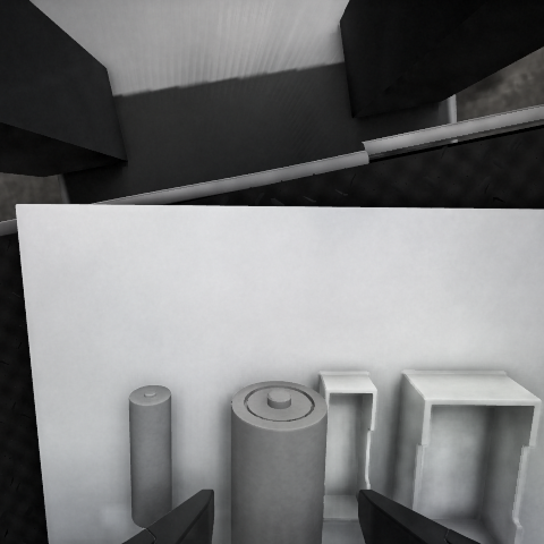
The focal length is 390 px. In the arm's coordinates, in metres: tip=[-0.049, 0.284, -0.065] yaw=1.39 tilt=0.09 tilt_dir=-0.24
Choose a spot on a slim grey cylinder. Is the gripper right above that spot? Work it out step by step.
Slim grey cylinder: at (156, 414)
Going straight down, the gripper lands at: (281, 448)
Gap right in the image: about -0.045 m
Gap up in the image: about 0.022 m
Image right, in the arm's axes = (cos(yaw), sin(yaw)) = (cos(1.39), sin(1.39)) = (0.180, 0.984)
Image up, in the arm's axes = (-sin(yaw), cos(yaw)) = (-0.984, 0.180)
Move = gap right * image right + gap up * image up = -0.045 * (0.180, 0.984) + 0.022 * (-0.984, 0.180) = (-0.030, -0.040) m
New position = tip + move = (-0.049, 0.284) + (-0.030, -0.040) = (-0.079, 0.244) m
Distance to move = sqrt((-0.030)^2 + (-0.040)^2) = 0.050 m
Lined up (within 0.02 m)? 0.050 >= 0.02, so no
